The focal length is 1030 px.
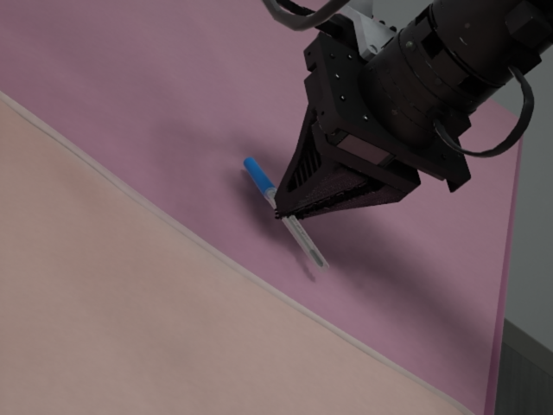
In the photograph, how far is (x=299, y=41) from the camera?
1.21 meters

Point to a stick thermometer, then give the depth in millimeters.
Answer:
(310,253), 579 millimeters

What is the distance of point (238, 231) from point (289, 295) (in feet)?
0.18

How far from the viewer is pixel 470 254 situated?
834 mm

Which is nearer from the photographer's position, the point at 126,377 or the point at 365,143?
the point at 126,377

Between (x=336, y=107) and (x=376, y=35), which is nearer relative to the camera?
(x=336, y=107)

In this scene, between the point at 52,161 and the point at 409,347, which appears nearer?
the point at 52,161

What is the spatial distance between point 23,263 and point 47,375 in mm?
69

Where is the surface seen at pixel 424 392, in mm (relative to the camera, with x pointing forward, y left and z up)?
(533, -77, -95)

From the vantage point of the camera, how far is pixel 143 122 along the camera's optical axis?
644 millimetres

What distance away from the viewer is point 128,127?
2.036 ft

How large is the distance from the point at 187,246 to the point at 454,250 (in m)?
0.35

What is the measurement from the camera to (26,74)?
59.4cm

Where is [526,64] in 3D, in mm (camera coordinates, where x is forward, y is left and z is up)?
(504, -122, 70)

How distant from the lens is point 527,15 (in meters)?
0.48

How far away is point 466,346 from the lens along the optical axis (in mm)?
639

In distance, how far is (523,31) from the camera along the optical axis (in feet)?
1.57

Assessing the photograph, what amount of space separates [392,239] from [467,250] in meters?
0.12
